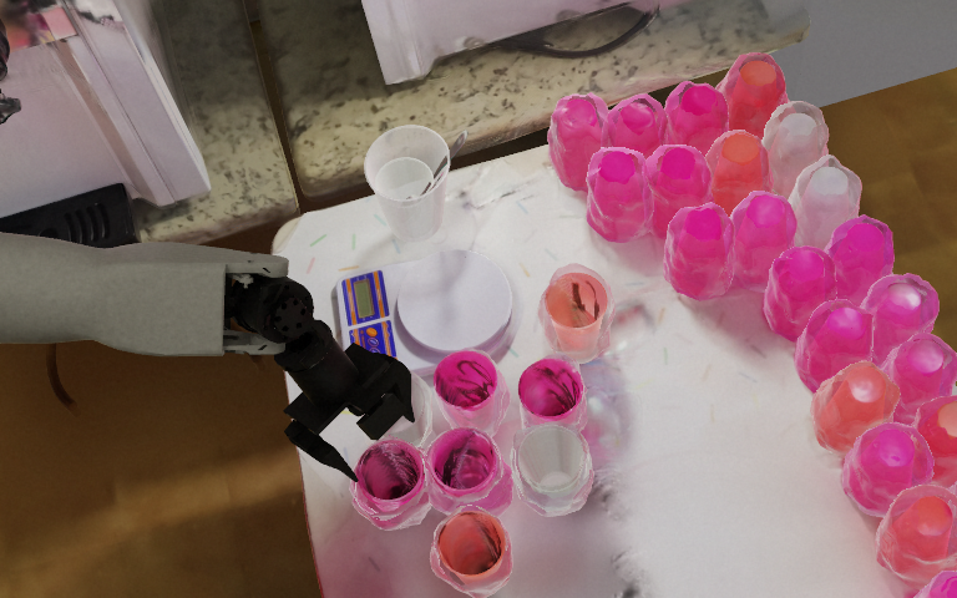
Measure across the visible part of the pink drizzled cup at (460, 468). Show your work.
Real size ≈ 8.5 cm
Edges: (442, 432), (476, 500)
Size in pixels = √((476 − 442)² + (500 − 432)²) = 76 px
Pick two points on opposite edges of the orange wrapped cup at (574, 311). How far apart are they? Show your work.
Real size ≈ 9.1 cm
Edges: (540, 298), (610, 326)
Size in pixels = √((610 − 540)² + (326 − 298)²) = 75 px
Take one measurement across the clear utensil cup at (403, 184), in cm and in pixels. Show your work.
Real size ≈ 15.1 cm
Edges: (397, 236), (412, 124)
Size in pixels = √((412 − 397)² + (236 − 124)²) = 113 px
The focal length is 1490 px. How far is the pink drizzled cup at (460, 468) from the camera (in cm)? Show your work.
Distance = focal length × real size ÷ size in pixels = 1490 × 8.5 ÷ 76 = 166.6 cm
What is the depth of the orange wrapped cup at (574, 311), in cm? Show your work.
Distance = focal length × real size ÷ size in pixels = 1490 × 9.1 ÷ 75 = 180.8 cm
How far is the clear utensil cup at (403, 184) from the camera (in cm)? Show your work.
Distance = focal length × real size ÷ size in pixels = 1490 × 15.1 ÷ 113 = 199.1 cm
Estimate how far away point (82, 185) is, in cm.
189.0
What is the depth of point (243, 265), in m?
1.397
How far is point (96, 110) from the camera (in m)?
1.742
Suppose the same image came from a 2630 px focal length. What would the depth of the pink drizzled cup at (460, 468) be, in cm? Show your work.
Distance = focal length × real size ÷ size in pixels = 2630 × 8.5 ÷ 76 = 294.1 cm
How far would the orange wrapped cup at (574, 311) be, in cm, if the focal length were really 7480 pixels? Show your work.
Distance = focal length × real size ÷ size in pixels = 7480 × 9.1 ÷ 75 = 907.6 cm
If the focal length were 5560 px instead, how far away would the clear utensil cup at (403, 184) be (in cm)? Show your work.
Distance = focal length × real size ÷ size in pixels = 5560 × 15.1 ÷ 113 = 743.0 cm
